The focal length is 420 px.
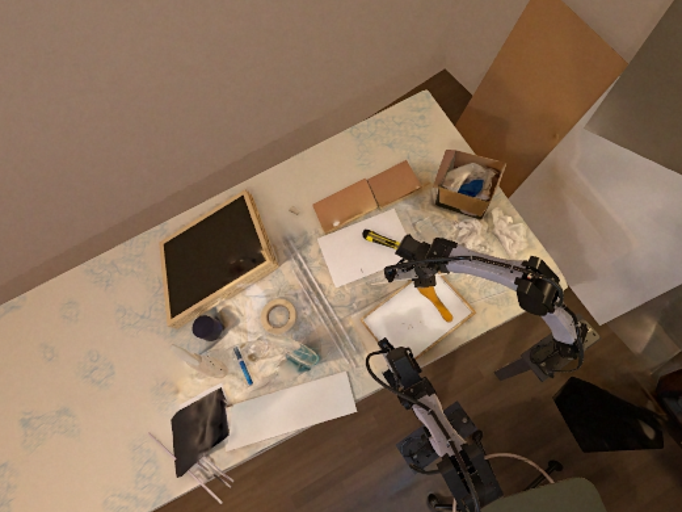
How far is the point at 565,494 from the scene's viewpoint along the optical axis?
4.003 ft

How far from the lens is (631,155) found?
1.546 metres

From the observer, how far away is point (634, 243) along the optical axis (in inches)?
63.77

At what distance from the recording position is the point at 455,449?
2.707ft

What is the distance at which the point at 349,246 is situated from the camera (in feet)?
4.814

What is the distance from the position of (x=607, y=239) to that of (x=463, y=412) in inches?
40.67

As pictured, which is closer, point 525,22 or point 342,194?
point 342,194

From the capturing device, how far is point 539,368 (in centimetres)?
122.4

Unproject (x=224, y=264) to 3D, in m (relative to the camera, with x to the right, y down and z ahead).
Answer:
(-0.399, 0.030, 1.460)

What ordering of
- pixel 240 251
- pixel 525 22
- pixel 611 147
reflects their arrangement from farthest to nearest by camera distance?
pixel 525 22, pixel 611 147, pixel 240 251

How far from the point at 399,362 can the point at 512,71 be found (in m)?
1.506

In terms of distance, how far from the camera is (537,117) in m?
1.846

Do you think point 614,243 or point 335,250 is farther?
point 614,243

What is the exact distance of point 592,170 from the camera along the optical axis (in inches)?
66.44

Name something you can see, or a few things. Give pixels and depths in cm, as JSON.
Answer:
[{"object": "white backing board", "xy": [411, 305], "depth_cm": 135.4}, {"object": "leaning white board", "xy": [588, 222], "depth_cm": 176.0}, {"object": "reddish-brown slab", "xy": [332, 219], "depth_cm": 150.1}, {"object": "white rectangular sheet", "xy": [348, 260], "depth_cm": 144.9}, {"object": "cardboard box", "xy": [478, 209], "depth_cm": 135.6}]

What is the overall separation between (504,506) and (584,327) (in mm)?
598

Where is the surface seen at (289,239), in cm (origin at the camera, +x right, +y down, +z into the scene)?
(-18.5, -5.7, 151.1)

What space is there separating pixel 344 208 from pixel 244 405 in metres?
0.738
